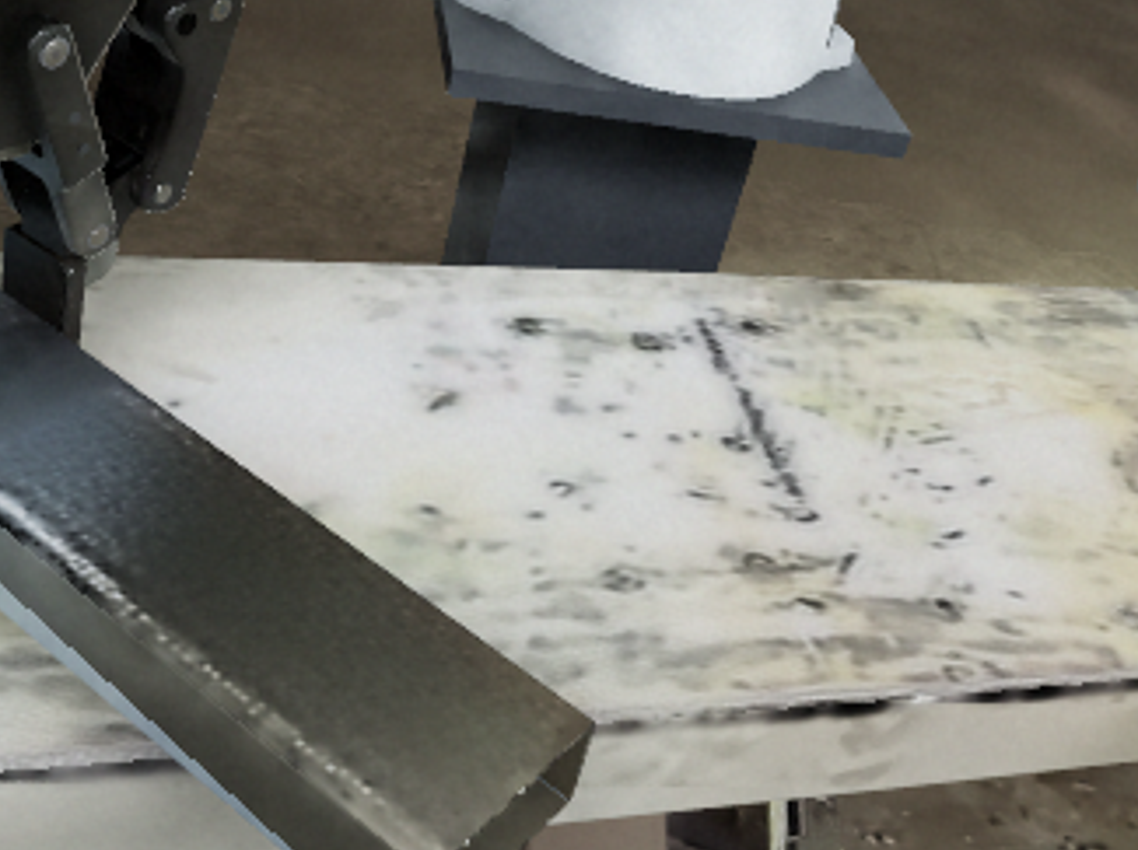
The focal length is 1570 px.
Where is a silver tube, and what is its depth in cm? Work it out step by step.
Pixel: (330, 687)
Edge pixels: (102, 699), (262, 480)
Size in pixels = √((262 − 102)² + (699 − 480)²) = 271 px
True size ≈ 5.5 cm
Depth = focal length × true size / size in pixels = 1570 × 5.5 / 271 = 31.9 cm
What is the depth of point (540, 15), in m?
0.659
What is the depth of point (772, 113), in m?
0.657
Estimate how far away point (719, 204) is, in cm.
74.7
